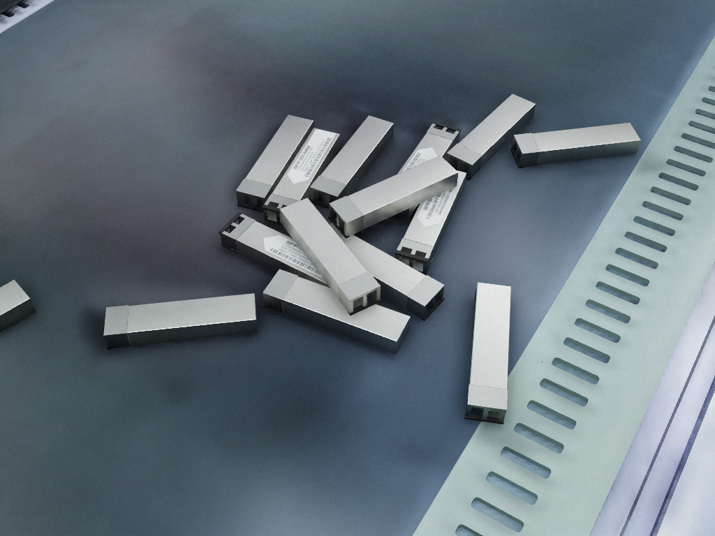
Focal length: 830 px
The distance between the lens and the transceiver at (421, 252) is 33.8 cm.
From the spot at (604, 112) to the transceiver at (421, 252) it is 14.1 cm.
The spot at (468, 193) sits 37.4 cm from the camera.
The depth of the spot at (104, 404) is 30.0 cm.
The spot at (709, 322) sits 32.8 cm from the camera.
